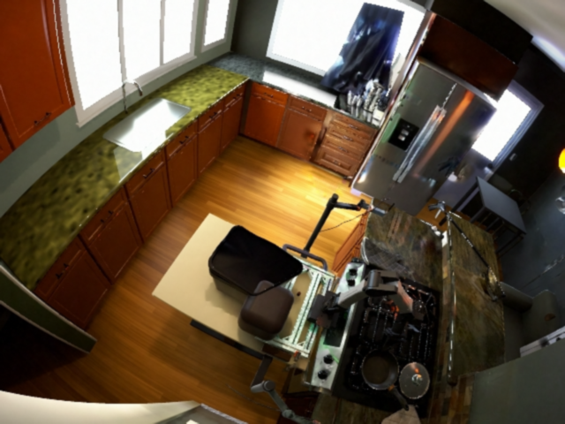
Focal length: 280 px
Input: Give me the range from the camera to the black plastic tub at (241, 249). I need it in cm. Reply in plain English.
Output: Somewhere near 128 cm.
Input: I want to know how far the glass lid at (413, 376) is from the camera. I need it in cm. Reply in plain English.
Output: About 107 cm.
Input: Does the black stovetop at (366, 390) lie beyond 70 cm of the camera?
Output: Yes
